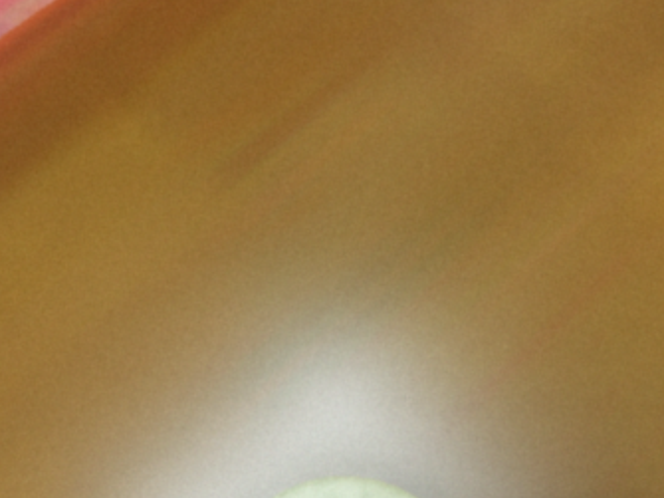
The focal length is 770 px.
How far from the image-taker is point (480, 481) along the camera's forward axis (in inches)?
4.37

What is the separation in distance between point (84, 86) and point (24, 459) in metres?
0.07

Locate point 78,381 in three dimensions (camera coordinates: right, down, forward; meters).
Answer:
(-0.040, 0.021, 0.121)

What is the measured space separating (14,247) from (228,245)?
36mm

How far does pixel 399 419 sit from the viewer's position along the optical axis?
0.12m

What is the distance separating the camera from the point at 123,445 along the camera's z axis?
117 mm

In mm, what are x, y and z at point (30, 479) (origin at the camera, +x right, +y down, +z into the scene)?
(-45, 35, 117)

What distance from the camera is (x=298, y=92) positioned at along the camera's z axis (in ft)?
0.45

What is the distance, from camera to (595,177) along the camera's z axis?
0.413 ft

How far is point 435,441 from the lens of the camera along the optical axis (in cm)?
11.4

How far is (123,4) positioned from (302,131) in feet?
0.14

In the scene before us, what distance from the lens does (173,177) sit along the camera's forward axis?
13.2 centimetres

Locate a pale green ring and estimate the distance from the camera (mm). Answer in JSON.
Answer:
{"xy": [328, 489], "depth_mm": 106}

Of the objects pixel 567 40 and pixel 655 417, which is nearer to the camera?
pixel 655 417

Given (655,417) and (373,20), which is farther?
(373,20)

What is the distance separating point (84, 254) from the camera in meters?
0.13
